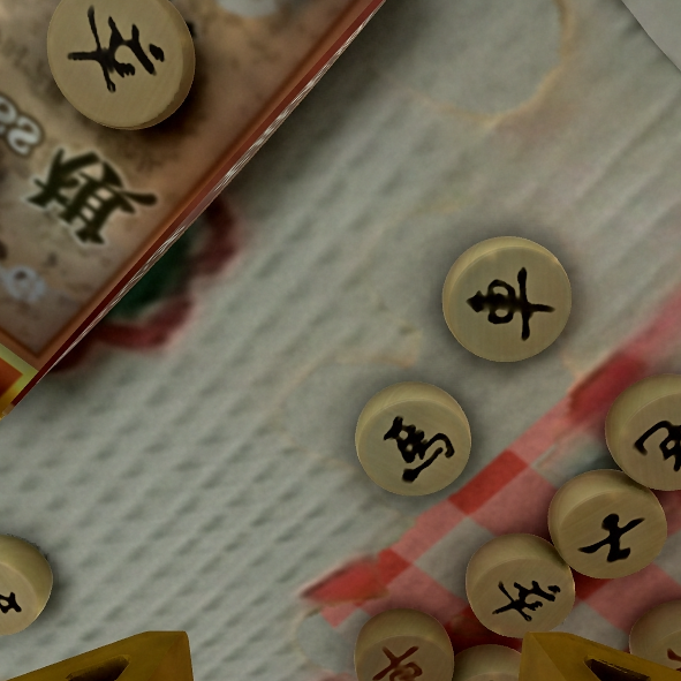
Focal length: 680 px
What's the depth to the black horse @ [395, 426] (cm)?
15.2 centimetres.
Measure how far the black advisor @ [615, 507] and the black horse @ [395, 426] are from each other. (in cm)
5.5 centimetres.
The black chariot @ [497, 275] from the red chariot @ [394, 650], distance (cm)?
10.2 centimetres.
What depth does the camera see the black advisor @ [615, 507] at (cm)?
15.9 centimetres.
Find the real distance, not the image one, between the surface at [1, 445] and the black soldier @ [501, 592]. (in cm)
12.9 centimetres.
Report the point-to-point distance between the surface at [237, 228] and the surface at [478, 175]. (in cm)
5.2 centimetres.
I want to know how far the surface at [252, 642] is from the surface at [23, 532]. (in cm)
6.9 centimetres.
What's the depth of the surface at [23, 532] in this frame (cm)?
17.8 centimetres.
